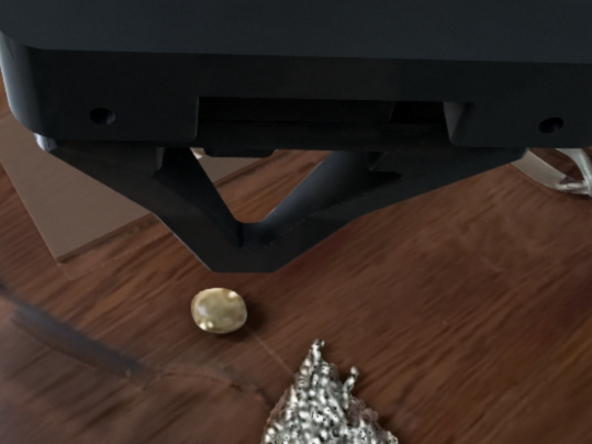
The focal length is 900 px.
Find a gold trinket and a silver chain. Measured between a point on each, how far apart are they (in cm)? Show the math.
Gold trinket: pixel (216, 307), depth ~ 23.0 cm
Silver chain: pixel (320, 410), depth ~ 22.1 cm
Gap across the image ~ 3.6 cm
Depth gap = 23.0 - 22.1 = 0.9 cm
Distance = sqrt(gap across the image**2 + depth gap**2) = sqrt(3.6**2 + 0.9**2) = 3.7 cm
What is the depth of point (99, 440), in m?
0.221
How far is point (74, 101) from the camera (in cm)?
8.5
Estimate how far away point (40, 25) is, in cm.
8.1
